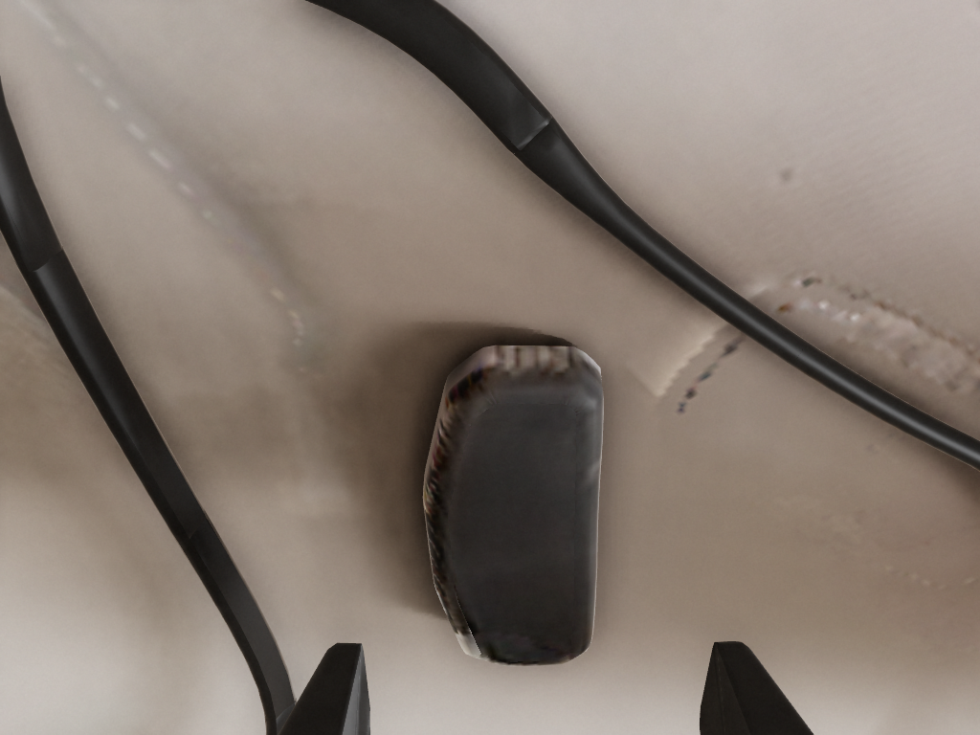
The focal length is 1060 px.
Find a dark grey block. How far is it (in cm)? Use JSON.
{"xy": [500, 560], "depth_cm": 12.7}
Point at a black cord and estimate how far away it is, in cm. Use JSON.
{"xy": [518, 118], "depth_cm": 8.6}
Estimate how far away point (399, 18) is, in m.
0.080
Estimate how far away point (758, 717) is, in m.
0.095
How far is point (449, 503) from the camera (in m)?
0.121
